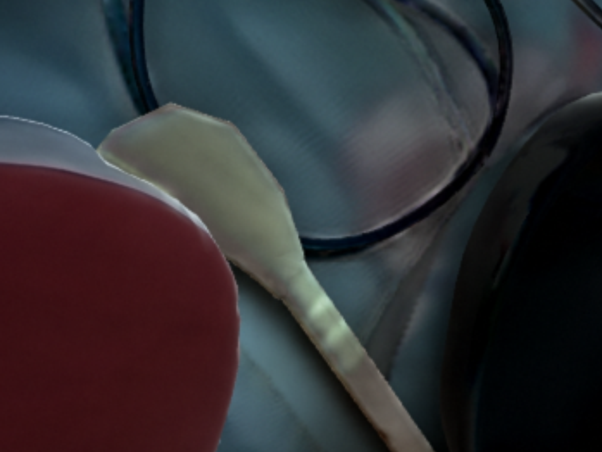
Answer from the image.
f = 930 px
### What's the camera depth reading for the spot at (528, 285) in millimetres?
363

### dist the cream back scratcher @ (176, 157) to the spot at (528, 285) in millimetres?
145

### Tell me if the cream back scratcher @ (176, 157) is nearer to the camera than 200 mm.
no

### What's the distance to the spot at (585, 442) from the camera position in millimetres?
387

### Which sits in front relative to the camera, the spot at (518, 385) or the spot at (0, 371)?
spot at (0, 371)

